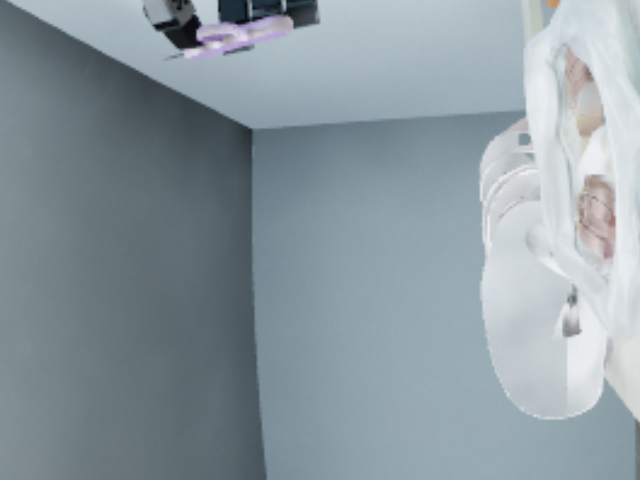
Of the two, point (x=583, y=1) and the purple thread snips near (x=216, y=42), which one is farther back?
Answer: The purple thread snips near (x=216, y=42)
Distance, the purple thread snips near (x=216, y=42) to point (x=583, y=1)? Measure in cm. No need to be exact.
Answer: Roughly 28 cm
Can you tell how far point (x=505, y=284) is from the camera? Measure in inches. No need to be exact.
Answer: Roughly 25 in
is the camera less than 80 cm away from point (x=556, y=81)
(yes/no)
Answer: Yes
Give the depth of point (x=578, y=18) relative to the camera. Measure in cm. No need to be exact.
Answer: Roughly 38 cm
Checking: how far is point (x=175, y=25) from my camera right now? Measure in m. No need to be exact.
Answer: Roughly 0.43 m
